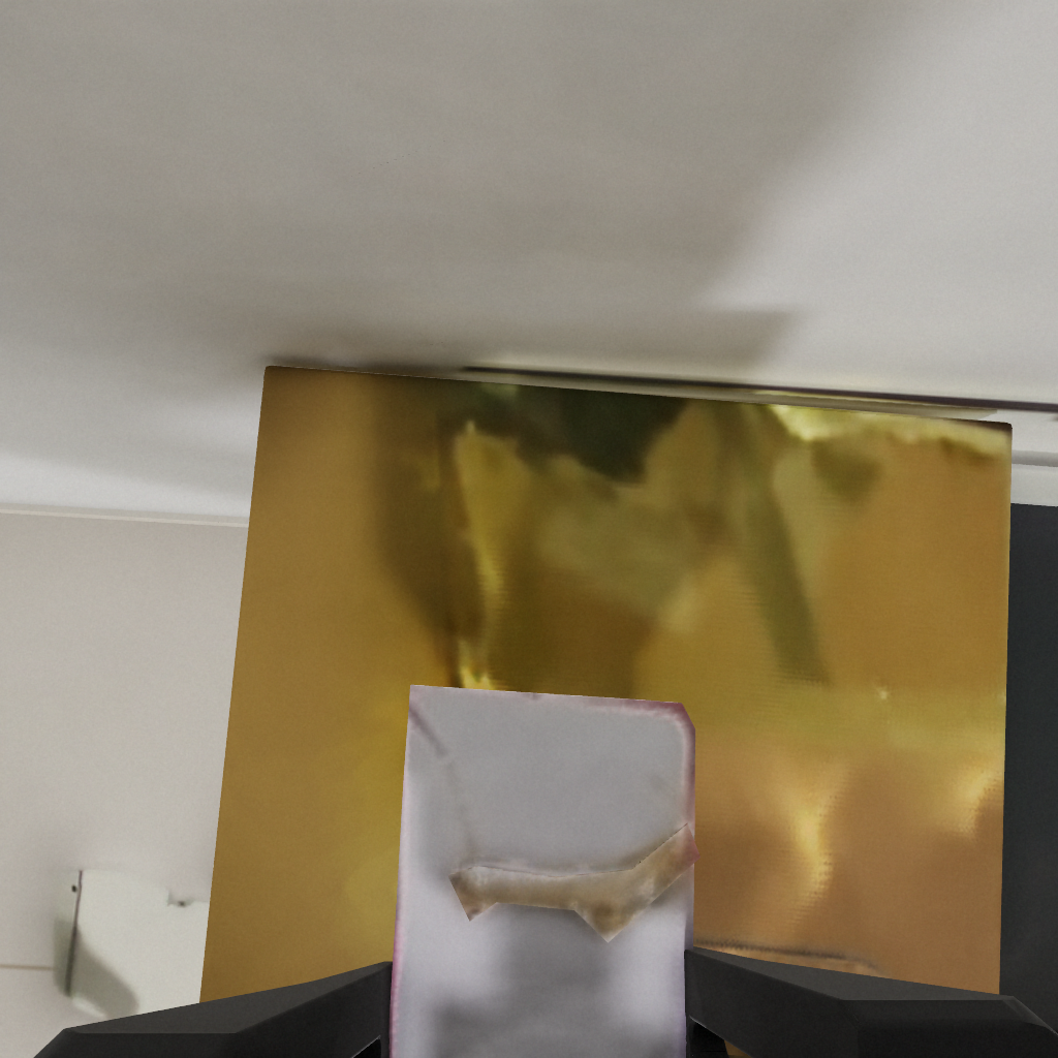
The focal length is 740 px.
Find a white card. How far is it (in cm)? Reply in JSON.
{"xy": [499, 806], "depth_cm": 12.9}
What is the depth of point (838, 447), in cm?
22.0
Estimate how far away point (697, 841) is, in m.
0.210
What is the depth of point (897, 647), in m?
0.216
